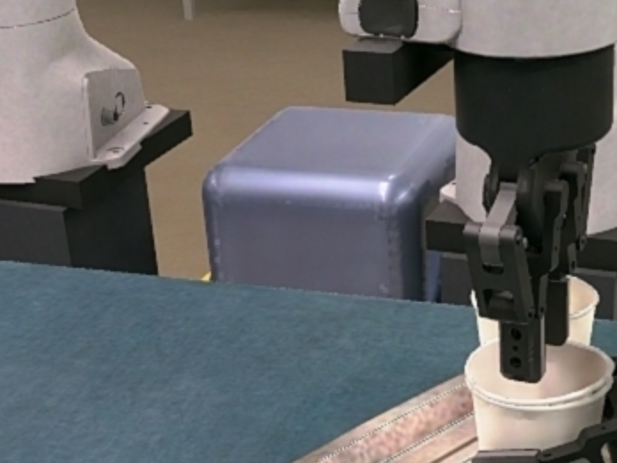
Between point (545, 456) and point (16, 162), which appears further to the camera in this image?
point (16, 162)

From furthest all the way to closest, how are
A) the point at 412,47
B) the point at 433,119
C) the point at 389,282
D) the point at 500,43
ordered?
the point at 433,119 > the point at 389,282 > the point at 412,47 > the point at 500,43

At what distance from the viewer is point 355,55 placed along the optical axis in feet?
2.085

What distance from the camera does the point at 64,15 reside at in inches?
48.71

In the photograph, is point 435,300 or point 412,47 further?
point 435,300

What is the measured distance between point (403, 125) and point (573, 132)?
668 mm

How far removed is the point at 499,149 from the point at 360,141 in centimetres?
62.8

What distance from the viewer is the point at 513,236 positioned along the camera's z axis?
612 millimetres

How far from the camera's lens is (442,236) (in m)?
1.091

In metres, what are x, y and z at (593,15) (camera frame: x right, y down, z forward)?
(0.124, -0.094, 0.597)

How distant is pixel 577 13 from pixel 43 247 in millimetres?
767

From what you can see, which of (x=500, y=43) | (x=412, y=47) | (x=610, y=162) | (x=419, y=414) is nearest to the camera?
(x=500, y=43)

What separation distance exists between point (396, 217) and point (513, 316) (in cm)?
51.9

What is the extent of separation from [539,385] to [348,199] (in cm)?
44.8

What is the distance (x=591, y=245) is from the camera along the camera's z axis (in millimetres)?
1038

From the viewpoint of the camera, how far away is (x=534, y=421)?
683mm

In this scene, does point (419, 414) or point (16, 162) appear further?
point (16, 162)

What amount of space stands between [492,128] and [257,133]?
0.683m

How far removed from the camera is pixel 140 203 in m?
1.355

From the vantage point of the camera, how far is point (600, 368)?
716 millimetres

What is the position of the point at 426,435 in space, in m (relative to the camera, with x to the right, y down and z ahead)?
(0.072, 0.125, 0.835)

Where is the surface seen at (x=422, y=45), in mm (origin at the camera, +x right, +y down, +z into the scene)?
(55, -89, 657)

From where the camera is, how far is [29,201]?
1261mm
